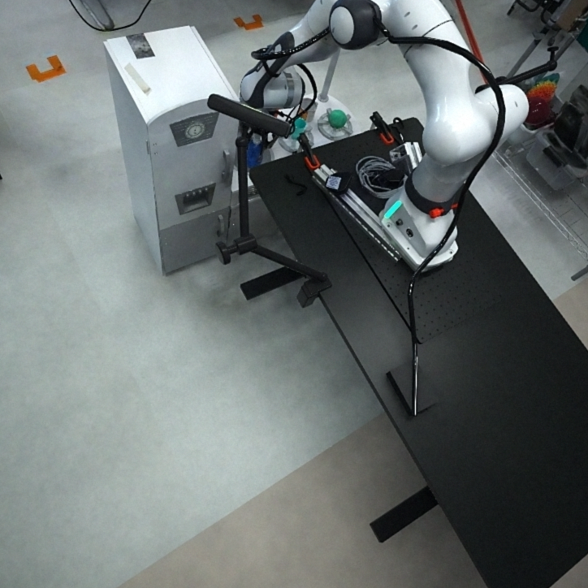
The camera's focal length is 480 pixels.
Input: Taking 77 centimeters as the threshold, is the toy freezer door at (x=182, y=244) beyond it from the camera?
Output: yes
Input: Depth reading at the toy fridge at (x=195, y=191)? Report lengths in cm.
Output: around 148 centimeters
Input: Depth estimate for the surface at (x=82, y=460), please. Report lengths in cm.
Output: around 159 centimeters
